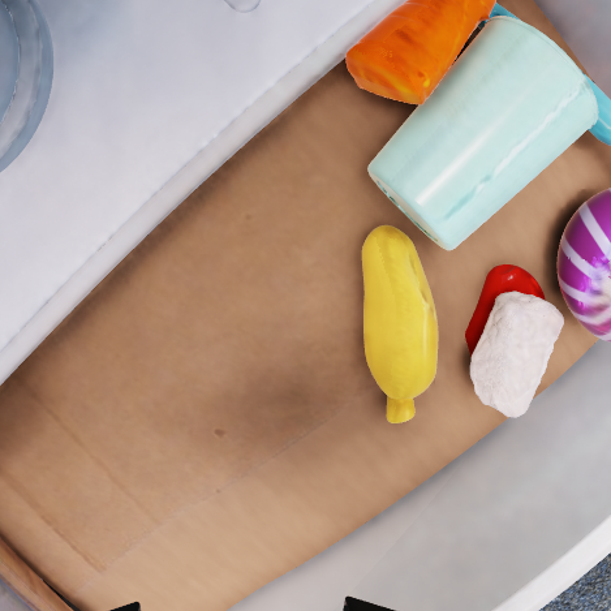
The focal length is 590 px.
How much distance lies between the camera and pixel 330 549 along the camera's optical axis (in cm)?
24.0

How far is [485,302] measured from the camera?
207 millimetres

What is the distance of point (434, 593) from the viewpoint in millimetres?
178

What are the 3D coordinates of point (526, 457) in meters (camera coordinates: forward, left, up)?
(0.201, -0.082, -0.054)

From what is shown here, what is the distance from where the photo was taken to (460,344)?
217 millimetres

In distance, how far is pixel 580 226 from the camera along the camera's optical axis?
0.592ft

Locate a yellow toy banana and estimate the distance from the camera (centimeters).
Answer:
[392,312], 18.8 centimeters

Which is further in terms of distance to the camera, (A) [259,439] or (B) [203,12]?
(A) [259,439]

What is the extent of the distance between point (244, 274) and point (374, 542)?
118mm

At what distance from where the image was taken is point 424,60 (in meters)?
0.158

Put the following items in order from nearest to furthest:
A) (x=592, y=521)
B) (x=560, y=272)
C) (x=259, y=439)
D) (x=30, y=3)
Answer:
(x=30, y=3) → (x=592, y=521) → (x=560, y=272) → (x=259, y=439)

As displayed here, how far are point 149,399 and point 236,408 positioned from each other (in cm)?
3.4

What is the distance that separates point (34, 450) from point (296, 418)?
0.111 m

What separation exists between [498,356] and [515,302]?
0.74 inches

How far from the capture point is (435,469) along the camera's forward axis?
23.2 cm

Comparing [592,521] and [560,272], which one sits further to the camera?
[560,272]

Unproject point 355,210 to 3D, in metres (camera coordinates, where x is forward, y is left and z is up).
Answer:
(0.202, -0.017, 0.033)

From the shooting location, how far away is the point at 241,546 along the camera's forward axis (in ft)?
0.790
